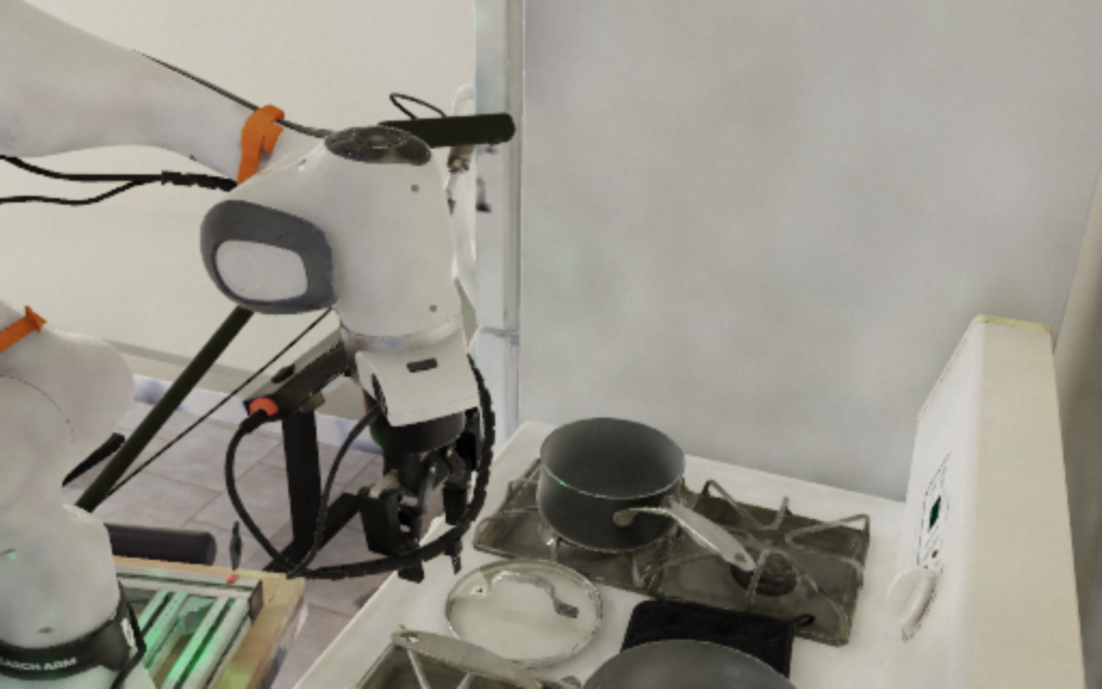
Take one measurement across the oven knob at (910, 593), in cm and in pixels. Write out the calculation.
True size ~ 3.3 cm
Edge pixels: (890, 583), (928, 602)
Size in the image = sqrt((928 - 890)**2 + (602 - 583)**2) = 42 px
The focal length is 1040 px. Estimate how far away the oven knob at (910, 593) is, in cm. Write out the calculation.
Distance from the camera = focal length * true size / size in the image = 1040 * 3.3 / 42 = 81.7 cm
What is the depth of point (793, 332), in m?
1.321
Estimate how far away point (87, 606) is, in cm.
95.1
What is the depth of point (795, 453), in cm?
138.7
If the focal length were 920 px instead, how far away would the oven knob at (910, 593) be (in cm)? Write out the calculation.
Distance from the camera = focal length * true size / size in the image = 920 * 3.3 / 42 = 72.3 cm
